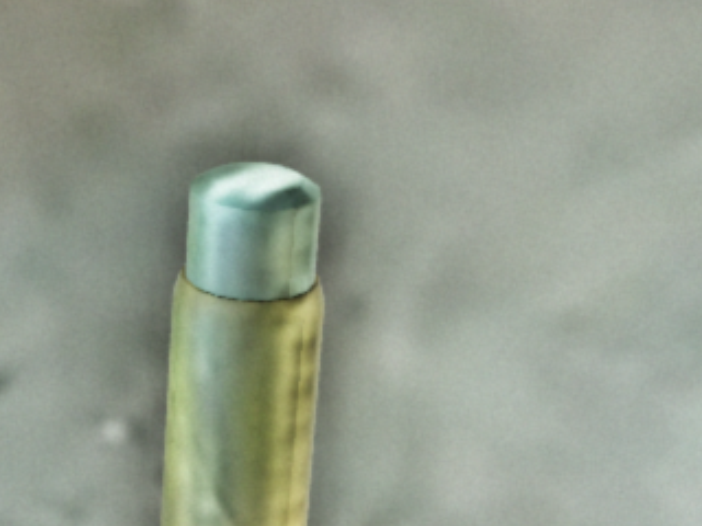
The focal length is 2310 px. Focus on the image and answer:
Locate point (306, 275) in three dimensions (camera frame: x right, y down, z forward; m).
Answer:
(-0.004, 0.001, 0.196)

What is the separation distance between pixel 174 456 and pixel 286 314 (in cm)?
1.7

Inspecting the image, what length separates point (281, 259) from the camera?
19.3 cm

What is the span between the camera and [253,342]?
0.194 m

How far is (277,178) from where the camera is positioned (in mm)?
196

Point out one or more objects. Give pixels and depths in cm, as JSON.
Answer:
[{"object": "yellow screwdriver", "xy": [224, 461], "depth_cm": 19.8}]

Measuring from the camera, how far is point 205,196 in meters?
0.193

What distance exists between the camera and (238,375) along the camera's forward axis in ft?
0.641

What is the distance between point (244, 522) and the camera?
200mm

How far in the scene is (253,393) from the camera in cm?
19.6

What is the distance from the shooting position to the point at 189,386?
0.648ft

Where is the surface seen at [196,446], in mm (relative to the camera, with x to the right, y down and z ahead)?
(-13, 16, 199)
